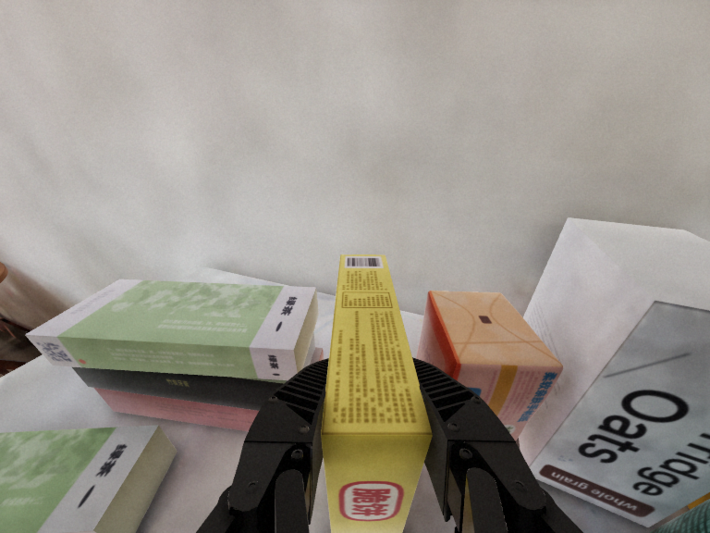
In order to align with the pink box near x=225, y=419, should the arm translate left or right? The answer is left.
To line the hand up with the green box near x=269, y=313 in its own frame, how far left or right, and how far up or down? It's 73 mm left and 25 mm up in the gripper's frame.
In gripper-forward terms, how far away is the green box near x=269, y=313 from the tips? 45 mm along the approach axis.
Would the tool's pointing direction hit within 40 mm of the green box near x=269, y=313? no
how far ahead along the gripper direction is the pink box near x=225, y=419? 56 mm from the fingertips.
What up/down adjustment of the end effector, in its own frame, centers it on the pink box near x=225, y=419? It's 70 mm down.
